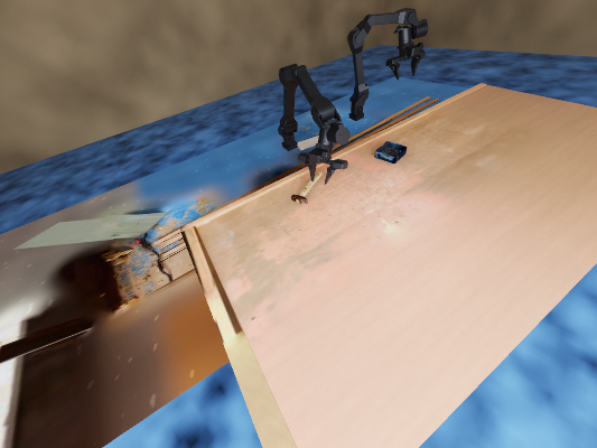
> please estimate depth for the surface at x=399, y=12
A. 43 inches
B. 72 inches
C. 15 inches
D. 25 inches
A
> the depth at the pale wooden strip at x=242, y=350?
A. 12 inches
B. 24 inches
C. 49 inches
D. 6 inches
B
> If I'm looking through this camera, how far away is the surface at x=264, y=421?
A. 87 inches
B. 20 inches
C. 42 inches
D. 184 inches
B
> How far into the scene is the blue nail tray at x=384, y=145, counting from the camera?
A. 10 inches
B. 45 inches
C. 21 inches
B
